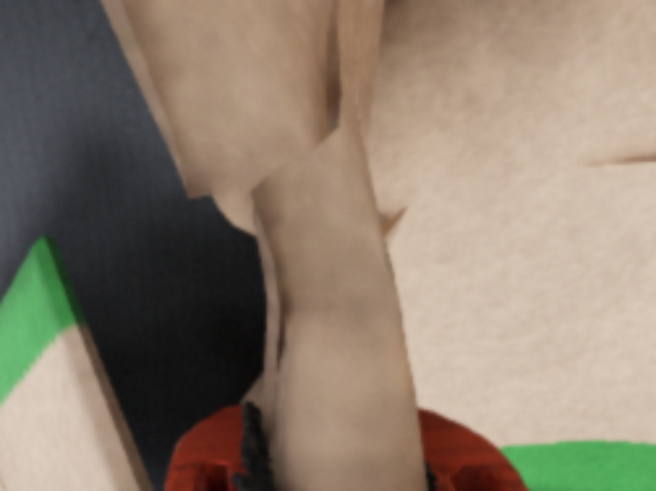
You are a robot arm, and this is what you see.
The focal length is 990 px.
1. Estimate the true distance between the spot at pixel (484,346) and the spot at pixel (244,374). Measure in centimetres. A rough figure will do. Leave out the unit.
6
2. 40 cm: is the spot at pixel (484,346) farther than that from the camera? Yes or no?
No
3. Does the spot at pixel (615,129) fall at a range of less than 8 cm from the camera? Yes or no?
No
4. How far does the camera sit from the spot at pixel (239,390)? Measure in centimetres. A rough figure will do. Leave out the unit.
25
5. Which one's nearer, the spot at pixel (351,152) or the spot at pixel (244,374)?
spot at pixel (351,152)
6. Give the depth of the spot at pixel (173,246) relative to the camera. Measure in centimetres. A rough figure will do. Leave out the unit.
22
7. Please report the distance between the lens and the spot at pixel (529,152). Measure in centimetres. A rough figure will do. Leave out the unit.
19
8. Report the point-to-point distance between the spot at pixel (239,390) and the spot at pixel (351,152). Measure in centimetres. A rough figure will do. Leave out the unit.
17
